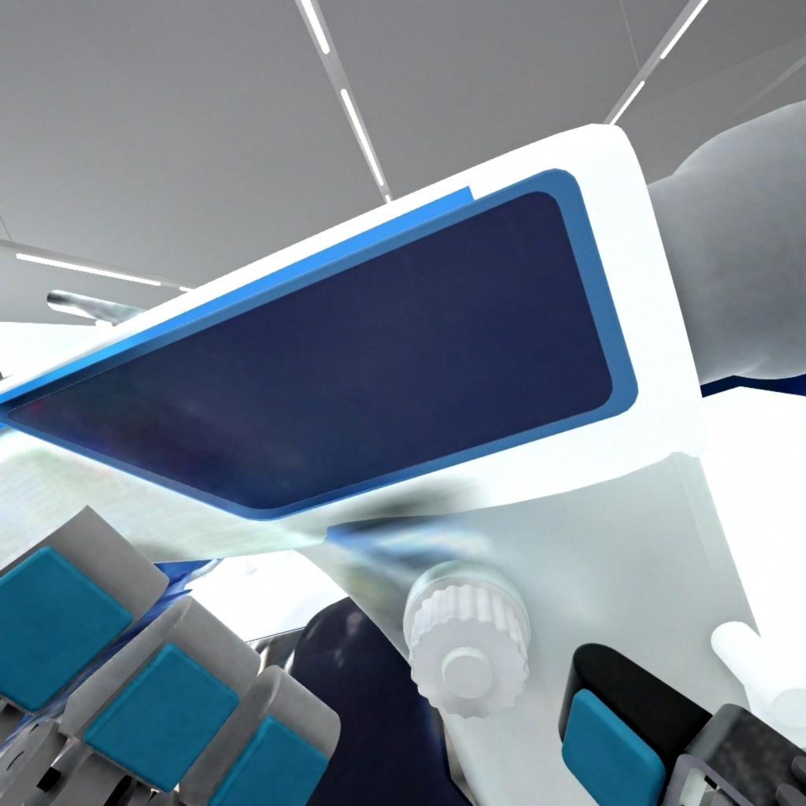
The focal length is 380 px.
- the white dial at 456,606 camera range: 10.2 centimeters
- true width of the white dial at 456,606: 3.7 centimeters
